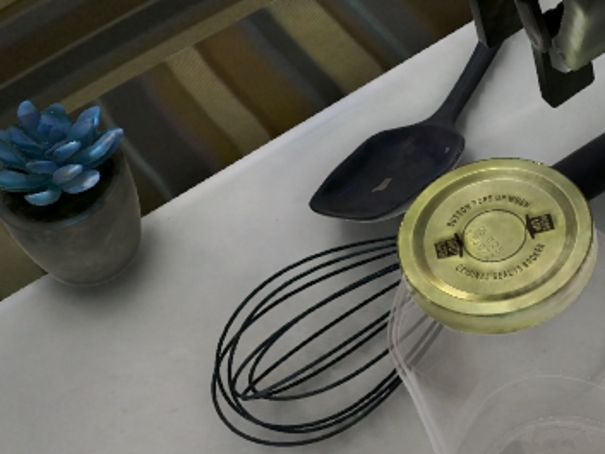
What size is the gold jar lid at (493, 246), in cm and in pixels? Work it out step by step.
True size ≈ 6.4 cm
Edge pixels: (401, 270), (592, 222)
Apparent size = √((592 - 401)² + (270 - 222)²) = 197 px
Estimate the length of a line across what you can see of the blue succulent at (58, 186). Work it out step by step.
True size ≈ 8.1 cm
Edge pixels: (41, 113), (82, 285)
Apparent size = √((82 - 41)² + (285 - 113)²) = 177 px
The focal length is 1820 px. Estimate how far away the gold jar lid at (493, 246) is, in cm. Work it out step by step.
Distance from the camera = focal length × true size / apparent size = 1820 × 6.4 / 197 = 59.1 cm
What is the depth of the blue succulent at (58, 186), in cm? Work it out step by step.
Distance from the camera = focal length × true size / apparent size = 1820 × 8.1 / 177 = 83.3 cm
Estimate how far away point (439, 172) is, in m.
0.832
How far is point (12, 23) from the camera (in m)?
1.319
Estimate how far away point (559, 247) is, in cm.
59.1
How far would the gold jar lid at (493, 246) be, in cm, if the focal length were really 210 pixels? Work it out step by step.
Distance from the camera = focal length × true size / apparent size = 210 × 6.4 / 197 = 6.8 cm
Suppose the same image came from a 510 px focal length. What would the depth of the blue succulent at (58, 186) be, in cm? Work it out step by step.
Distance from the camera = focal length × true size / apparent size = 510 × 8.1 / 177 = 23.3 cm
